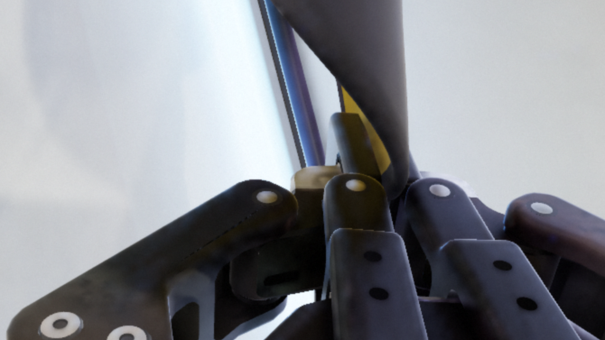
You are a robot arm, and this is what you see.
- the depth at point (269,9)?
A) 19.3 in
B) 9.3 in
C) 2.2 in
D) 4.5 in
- A
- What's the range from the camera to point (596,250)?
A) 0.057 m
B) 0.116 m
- B
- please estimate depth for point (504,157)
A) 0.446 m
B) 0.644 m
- A
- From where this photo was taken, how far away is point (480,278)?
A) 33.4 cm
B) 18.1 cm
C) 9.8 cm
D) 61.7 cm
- C
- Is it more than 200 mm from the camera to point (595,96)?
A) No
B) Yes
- B
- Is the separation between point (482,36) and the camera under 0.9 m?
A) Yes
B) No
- A
